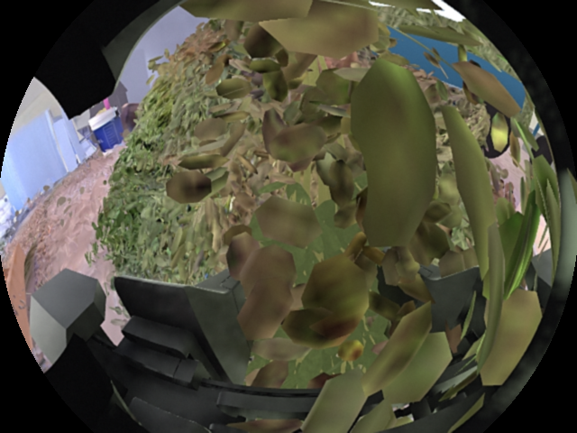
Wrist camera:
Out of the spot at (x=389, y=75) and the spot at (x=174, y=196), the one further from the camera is the spot at (x=174, y=196).
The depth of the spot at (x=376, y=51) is 9 centimeters.
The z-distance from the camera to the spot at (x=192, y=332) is 4 centimeters.
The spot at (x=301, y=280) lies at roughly 9 centimeters from the camera.
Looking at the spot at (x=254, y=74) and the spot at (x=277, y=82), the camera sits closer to the spot at (x=277, y=82).
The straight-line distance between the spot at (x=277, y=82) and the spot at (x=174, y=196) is 6 centimeters.
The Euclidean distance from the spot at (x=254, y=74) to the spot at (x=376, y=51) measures 9 centimeters.
